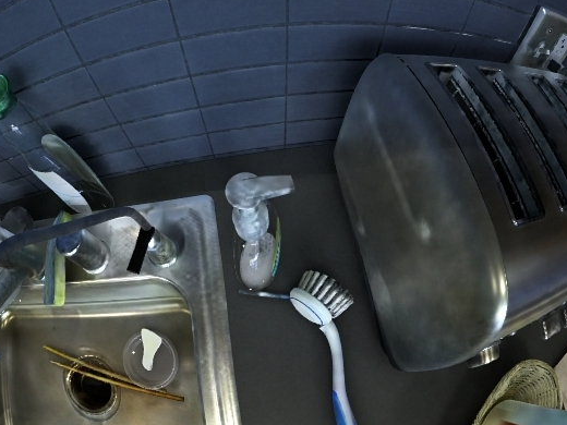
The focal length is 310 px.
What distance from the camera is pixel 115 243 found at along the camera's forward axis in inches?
13.96

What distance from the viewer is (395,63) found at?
0.20 meters

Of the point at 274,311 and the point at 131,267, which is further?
the point at 274,311

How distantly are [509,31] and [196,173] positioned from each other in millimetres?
449

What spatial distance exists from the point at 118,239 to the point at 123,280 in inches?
2.23

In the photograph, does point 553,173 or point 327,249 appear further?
point 327,249

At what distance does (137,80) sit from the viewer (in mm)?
266

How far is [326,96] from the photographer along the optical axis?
341 mm

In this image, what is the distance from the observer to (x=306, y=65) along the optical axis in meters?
0.29

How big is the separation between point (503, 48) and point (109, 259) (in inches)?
22.42

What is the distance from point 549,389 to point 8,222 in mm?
791

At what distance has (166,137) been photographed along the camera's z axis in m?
0.36

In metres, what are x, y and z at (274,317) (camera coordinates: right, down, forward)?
(-0.009, 0.115, 0.324)

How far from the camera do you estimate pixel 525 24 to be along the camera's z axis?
24.2 cm

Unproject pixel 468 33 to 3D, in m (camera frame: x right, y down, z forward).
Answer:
(0.212, -0.202, 0.263)

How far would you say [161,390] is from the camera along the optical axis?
0.38 meters

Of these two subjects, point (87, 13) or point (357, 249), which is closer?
point (87, 13)
